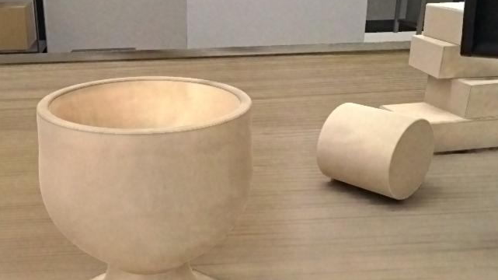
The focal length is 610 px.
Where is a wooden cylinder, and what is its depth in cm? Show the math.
Location: (374, 148)
Opposite edges: (321, 129), (429, 165)
Span in the image = √((429 − 321)² + (165 − 129)²) = 114 px
Physical span ≈ 4.1 cm
Distance = focal length × physical span / span in the image = 610 × 4.1 / 114 = 21.9 cm
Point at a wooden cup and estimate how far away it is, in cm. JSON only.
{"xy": [147, 178], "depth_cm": 11.5}
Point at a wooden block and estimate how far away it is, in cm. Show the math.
Location: (476, 90)
Opposite edges: (491, 77), (491, 115)
Span in the image = 115 − 77 = 38 px
Physical span ≈ 1.7 cm
Distance = focal length × physical span / span in the image = 610 × 1.7 / 38 = 27.3 cm
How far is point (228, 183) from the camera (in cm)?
12.2
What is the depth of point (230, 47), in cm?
50.4
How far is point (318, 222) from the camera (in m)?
0.203
